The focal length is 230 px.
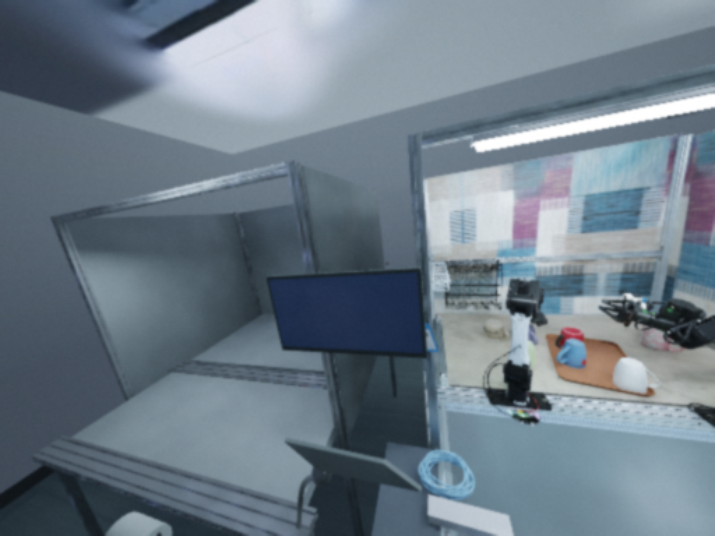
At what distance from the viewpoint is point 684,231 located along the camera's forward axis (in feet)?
3.706

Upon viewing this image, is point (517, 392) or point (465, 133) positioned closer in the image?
point (465, 133)

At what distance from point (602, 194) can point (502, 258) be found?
581 mm

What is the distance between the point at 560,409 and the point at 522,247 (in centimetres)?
94.1

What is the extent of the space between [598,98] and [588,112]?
25mm

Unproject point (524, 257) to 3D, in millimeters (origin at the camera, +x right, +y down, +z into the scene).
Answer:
(1030, -65, 1419)

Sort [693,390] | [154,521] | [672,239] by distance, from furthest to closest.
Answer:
[672,239] > [693,390] > [154,521]

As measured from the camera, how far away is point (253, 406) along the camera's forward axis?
102.4 cm

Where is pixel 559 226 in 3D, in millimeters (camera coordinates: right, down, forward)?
(1188, -243, 1355)

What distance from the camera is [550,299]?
1.472 metres

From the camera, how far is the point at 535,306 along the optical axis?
0.803 metres

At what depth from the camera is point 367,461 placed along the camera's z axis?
35.3 cm

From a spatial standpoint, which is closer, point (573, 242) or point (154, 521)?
point (154, 521)

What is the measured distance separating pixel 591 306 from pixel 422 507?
155.9 centimetres

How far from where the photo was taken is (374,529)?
22.40 inches

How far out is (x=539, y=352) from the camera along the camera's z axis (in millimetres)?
1126

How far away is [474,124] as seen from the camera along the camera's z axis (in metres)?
0.504
